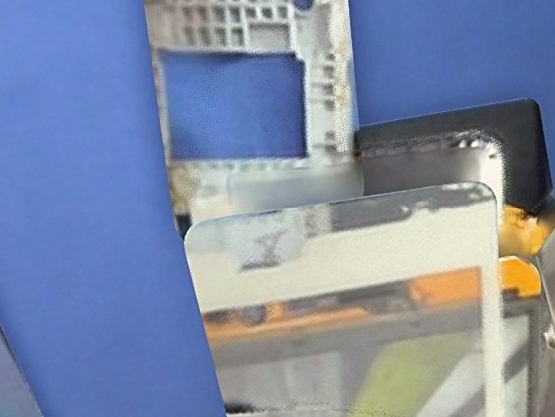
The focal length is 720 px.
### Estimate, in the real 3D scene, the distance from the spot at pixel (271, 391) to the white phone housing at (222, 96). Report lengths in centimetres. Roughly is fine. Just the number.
7

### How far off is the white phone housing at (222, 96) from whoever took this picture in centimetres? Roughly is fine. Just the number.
16

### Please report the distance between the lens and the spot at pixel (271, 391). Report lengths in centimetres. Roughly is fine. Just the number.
14

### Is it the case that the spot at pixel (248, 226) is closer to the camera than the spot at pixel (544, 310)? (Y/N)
Y.

